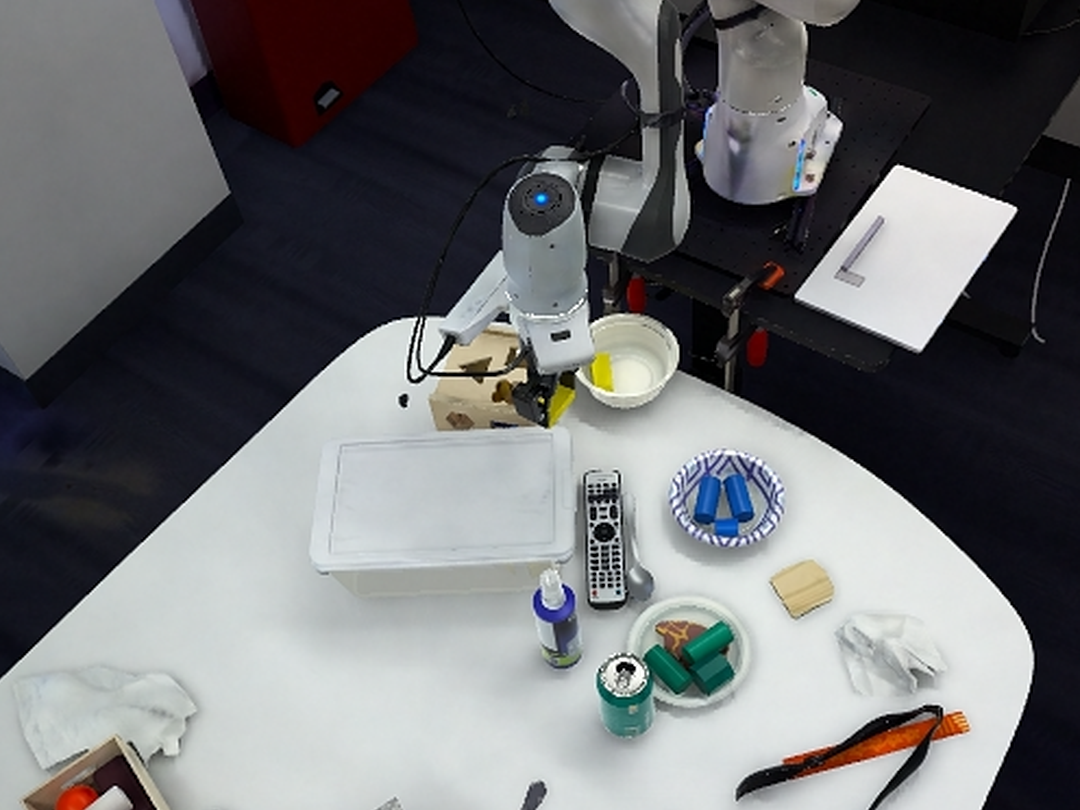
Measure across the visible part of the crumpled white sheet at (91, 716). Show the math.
Actual span ≈ 22.6 cm
Endpoints: (19, 718), (188, 714)
Apparent span = sqrt((188 - 19)^2 + (718 - 714)^2) = 169 px
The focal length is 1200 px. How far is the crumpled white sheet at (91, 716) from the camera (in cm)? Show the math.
Distance from the camera = focal length * actual span / apparent span = 1200 * 22.6 / 169 = 160.5 cm
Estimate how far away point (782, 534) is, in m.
1.586
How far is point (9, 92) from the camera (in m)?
2.381
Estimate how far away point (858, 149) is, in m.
1.751
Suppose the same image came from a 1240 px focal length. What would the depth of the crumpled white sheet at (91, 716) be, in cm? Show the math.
Distance from the camera = focal length * actual span / apparent span = 1240 * 22.6 / 169 = 165.8 cm
